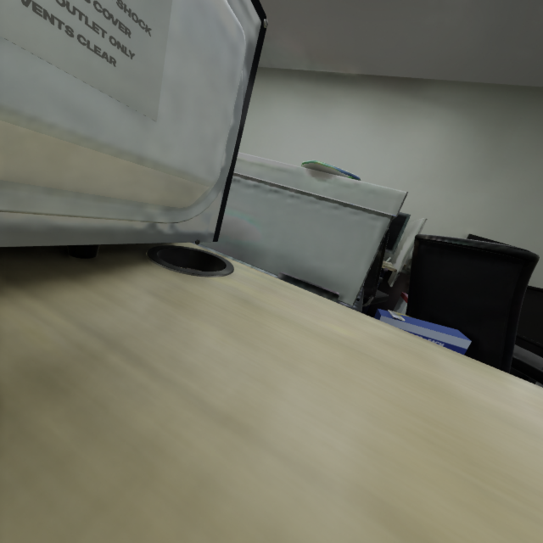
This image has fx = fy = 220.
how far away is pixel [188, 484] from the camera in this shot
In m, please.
0.064 m
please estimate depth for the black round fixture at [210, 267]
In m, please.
0.290 m
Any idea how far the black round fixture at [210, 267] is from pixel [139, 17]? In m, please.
0.220 m
